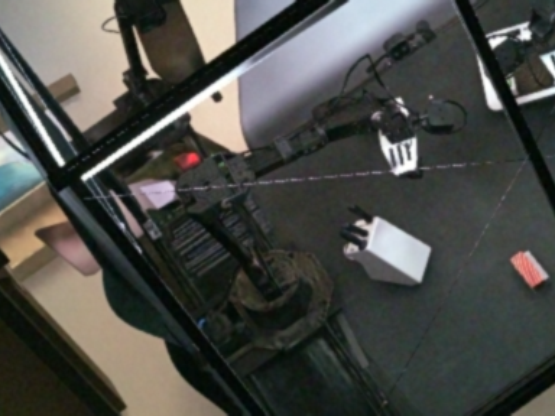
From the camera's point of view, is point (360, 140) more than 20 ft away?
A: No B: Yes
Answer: A
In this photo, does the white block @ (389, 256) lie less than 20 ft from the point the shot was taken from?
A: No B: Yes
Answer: B
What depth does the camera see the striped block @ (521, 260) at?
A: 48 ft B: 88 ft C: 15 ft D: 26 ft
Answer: C
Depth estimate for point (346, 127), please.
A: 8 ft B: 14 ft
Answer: B
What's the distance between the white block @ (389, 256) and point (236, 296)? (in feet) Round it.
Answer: 1 ft
